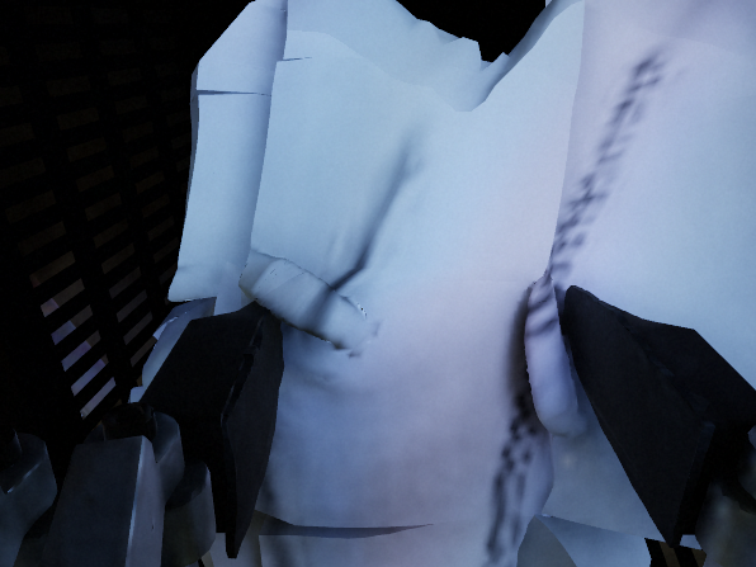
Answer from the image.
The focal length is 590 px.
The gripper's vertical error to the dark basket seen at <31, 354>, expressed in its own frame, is 4.2 cm down.
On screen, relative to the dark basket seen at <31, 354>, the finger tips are higher.
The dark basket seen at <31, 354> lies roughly 14.1 cm from the fingertips.
